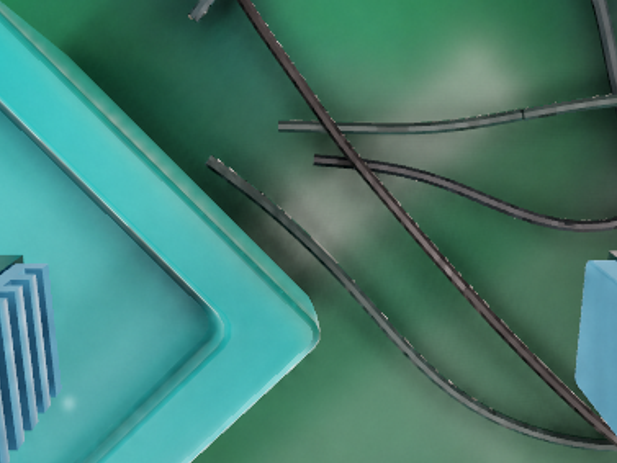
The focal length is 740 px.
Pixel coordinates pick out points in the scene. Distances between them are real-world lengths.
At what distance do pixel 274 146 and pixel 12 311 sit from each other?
131mm

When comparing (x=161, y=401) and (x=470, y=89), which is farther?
(x=470, y=89)

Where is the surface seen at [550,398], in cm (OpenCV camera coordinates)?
(6.6, 4.5, 20.0)

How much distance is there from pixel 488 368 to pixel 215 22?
0.120m

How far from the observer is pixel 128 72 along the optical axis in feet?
0.666

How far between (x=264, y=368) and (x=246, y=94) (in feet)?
0.295

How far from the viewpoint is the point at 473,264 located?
19.9 cm

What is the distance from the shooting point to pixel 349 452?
0.206 m

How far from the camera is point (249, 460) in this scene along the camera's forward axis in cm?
20.8

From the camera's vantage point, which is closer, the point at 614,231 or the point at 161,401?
the point at 161,401

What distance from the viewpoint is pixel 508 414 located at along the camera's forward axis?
0.661 feet

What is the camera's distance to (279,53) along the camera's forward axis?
0.636 ft

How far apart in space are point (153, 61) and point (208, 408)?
105mm

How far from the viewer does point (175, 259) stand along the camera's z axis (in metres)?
0.136

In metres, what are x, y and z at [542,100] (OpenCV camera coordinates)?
(0.061, -0.034, 0.195)

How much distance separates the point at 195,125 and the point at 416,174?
61 millimetres

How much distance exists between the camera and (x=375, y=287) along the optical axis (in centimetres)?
20.2

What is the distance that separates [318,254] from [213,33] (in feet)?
0.218

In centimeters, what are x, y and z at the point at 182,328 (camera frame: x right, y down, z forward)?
(-2.6, 2.0, 15.0)

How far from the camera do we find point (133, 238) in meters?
0.148
